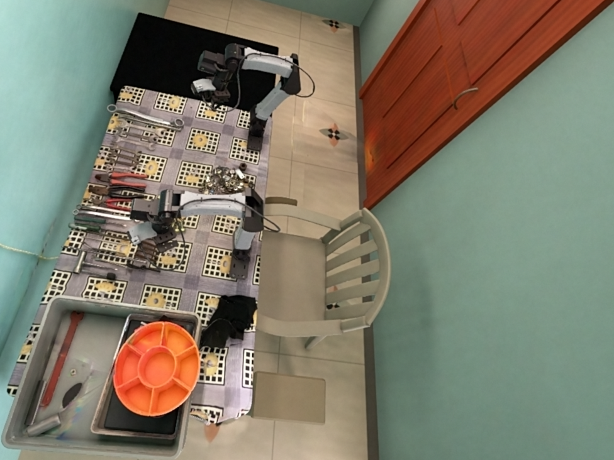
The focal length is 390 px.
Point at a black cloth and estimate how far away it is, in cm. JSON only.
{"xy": [236, 320], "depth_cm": 136.1}
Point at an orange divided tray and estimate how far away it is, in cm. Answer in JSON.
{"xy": [158, 362], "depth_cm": 113.3}
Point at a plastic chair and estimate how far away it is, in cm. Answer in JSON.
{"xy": [296, 276], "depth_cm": 177.5}
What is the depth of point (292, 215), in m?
1.723
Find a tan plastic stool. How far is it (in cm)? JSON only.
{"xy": [290, 401], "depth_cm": 152.0}
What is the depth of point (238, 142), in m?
1.752
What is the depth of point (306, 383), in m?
1.562
